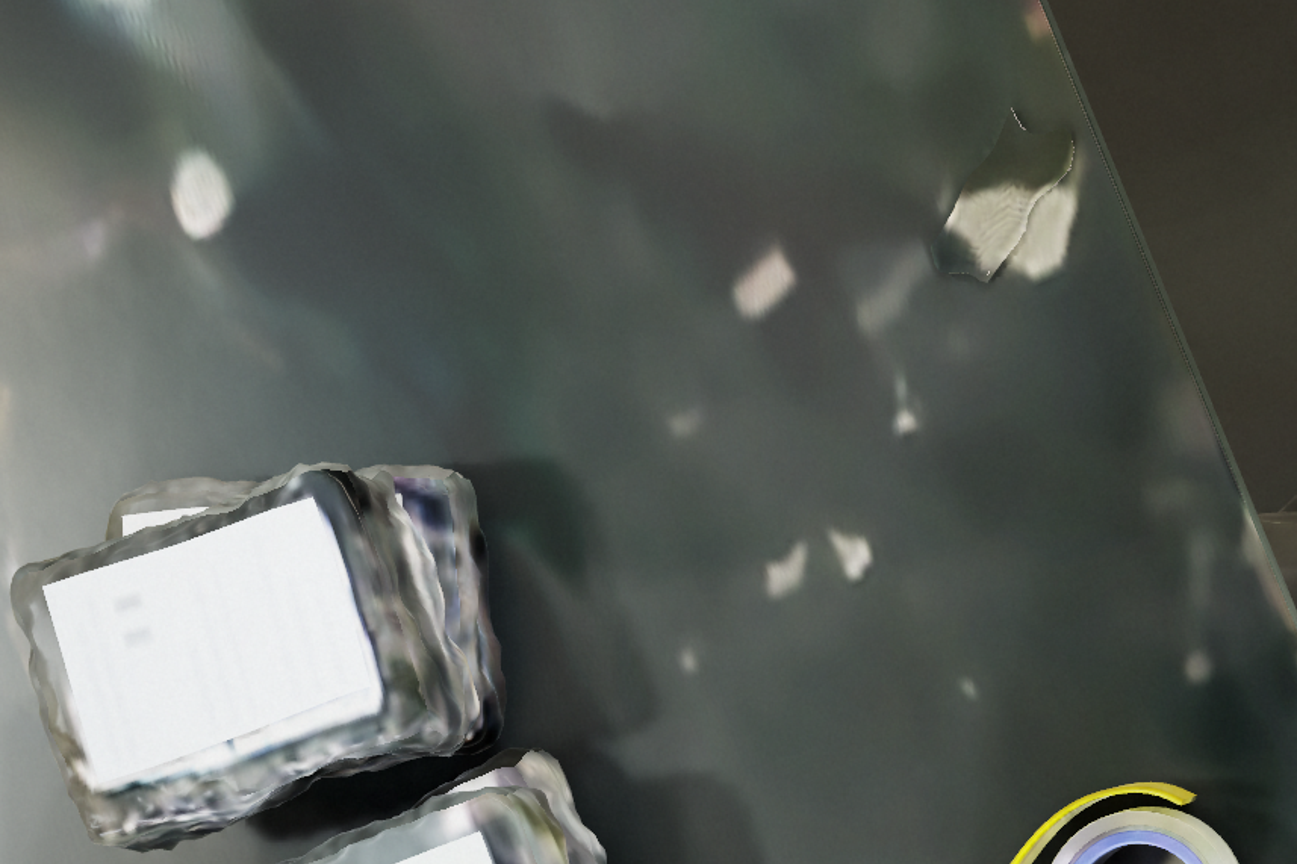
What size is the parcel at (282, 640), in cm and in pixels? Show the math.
True size ~ 19.5 cm
Endpoints: (42, 723), (440, 586)
Size in pixels = sqrt((440 - 42)**2 + (723 - 586)**2) = 421 px
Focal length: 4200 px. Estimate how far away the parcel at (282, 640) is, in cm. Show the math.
Depth = focal length * true size / size in pixels = 4200 * 19.5 / 421 = 194.5 cm
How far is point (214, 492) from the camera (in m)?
2.01
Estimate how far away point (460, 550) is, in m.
1.99
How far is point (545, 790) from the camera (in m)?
1.97
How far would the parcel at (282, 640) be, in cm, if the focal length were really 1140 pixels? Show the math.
Depth = focal length * true size / size in pixels = 1140 * 19.5 / 421 = 52.8 cm
